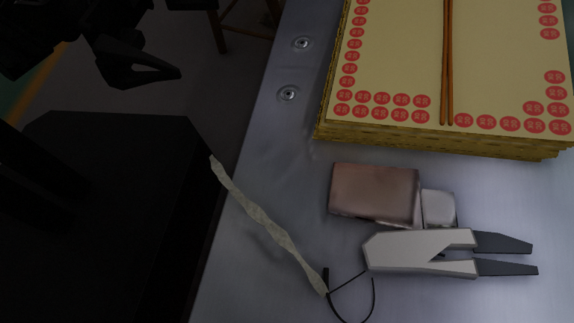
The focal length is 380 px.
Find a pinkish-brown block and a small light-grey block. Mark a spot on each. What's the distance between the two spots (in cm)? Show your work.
Pinkish-brown block: pixel (356, 200), depth ≈ 26.6 cm
Small light-grey block: pixel (443, 207), depth ≈ 24.8 cm
Difference across the image ≈ 5.4 cm
Depth difference = 26.6 − 24.8 = 1.8 cm
Straight-line distance = √(difference across the image² + depth difference²) = √(5.4² + 1.8²) = 5.7 cm
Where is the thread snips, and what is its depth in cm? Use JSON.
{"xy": [381, 251], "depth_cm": 24.1}
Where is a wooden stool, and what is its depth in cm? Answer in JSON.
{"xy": [219, 33], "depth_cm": 142.1}
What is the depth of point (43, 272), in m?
0.897
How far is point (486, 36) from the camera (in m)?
0.287
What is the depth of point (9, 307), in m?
0.869
